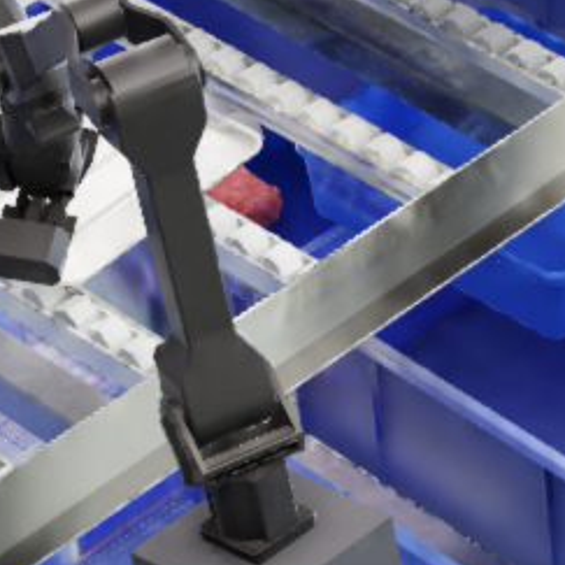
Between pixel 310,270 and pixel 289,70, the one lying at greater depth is pixel 289,70.
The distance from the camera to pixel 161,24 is eleven feet.
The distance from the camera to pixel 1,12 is twelve feet.
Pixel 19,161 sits twelve feet from the camera.
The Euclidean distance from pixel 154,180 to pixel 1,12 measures one foot.
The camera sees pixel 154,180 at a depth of eleven feet.
